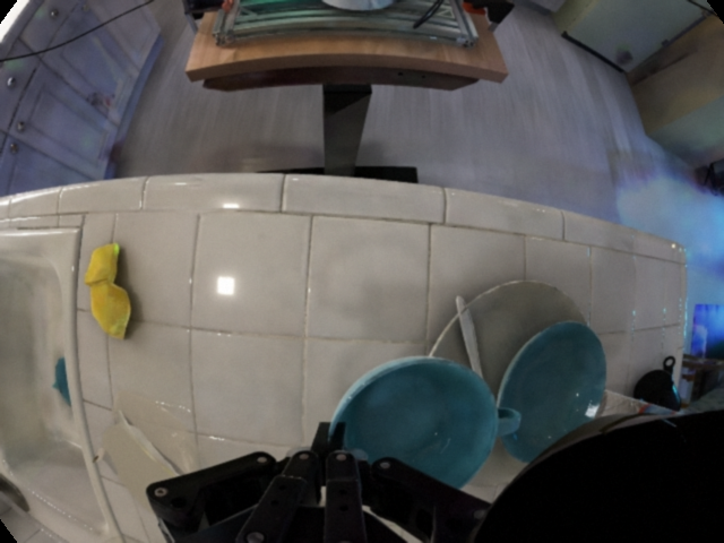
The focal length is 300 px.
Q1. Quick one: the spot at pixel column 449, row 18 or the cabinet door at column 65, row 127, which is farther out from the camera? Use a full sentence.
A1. For the cabinet door at column 65, row 127 versus the spot at pixel column 449, row 18, the deeper object is the cabinet door at column 65, row 127.

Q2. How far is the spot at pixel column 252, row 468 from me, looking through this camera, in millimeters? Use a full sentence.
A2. The camera is separated from the spot at pixel column 252, row 468 by 101 millimeters.

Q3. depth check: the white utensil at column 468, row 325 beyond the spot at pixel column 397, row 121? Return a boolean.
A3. false

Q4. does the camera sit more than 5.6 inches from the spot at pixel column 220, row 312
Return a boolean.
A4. true

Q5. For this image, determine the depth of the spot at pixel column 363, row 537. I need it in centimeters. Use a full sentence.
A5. Measured from the camera, the spot at pixel column 363, row 537 is 6.2 centimeters away.

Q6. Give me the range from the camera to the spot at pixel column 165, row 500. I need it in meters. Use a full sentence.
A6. The spot at pixel column 165, row 500 is at a depth of 0.067 meters.

